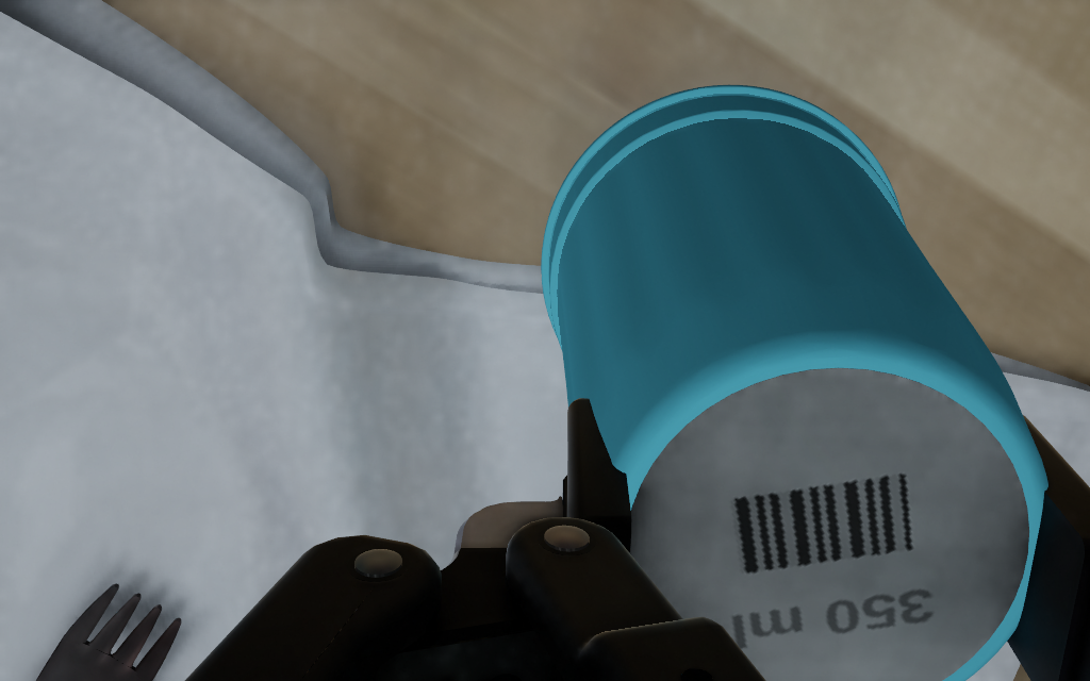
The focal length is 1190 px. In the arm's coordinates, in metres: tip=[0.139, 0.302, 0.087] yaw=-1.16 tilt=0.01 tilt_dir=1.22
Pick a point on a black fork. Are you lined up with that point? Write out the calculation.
Black fork: pixel (87, 666)
Going straight down, the gripper lands at: (705, 250)
Gap right in the image: about -0.151 m
Gap up in the image: about -0.119 m
Image right, in the arm's axes = (cos(yaw), sin(yaw)) = (cos(-1.16), sin(-1.16)) = (0.399, -0.917)
Image up, in the arm's axes = (-sin(yaw), cos(yaw)) = (0.917, 0.399)
Move = gap right * image right + gap up * image up = -0.151 * (0.399, -0.917) + (-0.119) * (0.917, 0.399) = (-0.169, 0.091) m
Goal = tip + move = (0.139, 0.302) + (-0.169, 0.091) = (-0.030, 0.393) m
Distance to move = sqrt((-0.169)^2 + 0.091^2) = 0.192 m
Lined up (within 0.02 m)? 0.192 >= 0.02, so no
